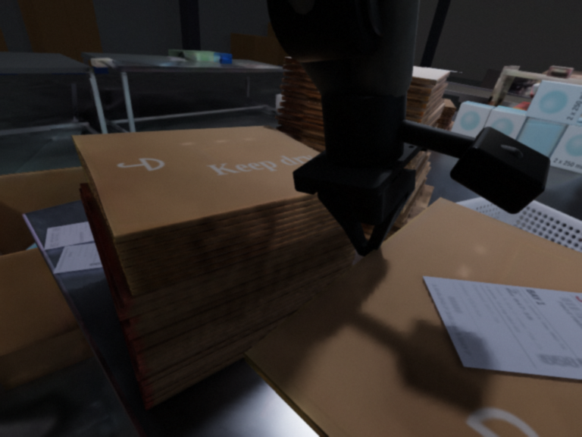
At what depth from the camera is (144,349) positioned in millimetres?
296

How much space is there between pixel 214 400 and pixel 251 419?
51 mm

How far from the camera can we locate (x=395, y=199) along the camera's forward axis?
0.212 m

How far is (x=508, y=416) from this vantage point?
153 mm

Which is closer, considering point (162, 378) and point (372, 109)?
point (372, 109)

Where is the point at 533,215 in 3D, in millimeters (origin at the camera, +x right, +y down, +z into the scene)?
(533, -7, 666)

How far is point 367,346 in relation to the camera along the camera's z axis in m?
0.181

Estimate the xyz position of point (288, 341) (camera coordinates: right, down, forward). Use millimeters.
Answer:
(-2, 73, 179)

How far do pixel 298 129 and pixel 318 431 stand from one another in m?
0.520

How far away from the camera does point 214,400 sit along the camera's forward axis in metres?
0.361

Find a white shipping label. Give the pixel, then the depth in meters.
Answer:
[476, 324], 0.200 meters

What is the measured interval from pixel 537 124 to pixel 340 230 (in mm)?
1379

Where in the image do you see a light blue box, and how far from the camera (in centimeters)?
(560, 100), 121.2 centimeters

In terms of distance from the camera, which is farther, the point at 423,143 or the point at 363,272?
the point at 363,272

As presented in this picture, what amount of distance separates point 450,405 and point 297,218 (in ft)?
0.734

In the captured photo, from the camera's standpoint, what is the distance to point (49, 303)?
0.878m

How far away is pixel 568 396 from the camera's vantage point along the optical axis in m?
0.165

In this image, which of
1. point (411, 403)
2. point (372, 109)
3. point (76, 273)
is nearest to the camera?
point (411, 403)

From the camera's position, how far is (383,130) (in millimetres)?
193

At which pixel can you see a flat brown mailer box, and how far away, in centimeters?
[160,172], 33.1 centimeters
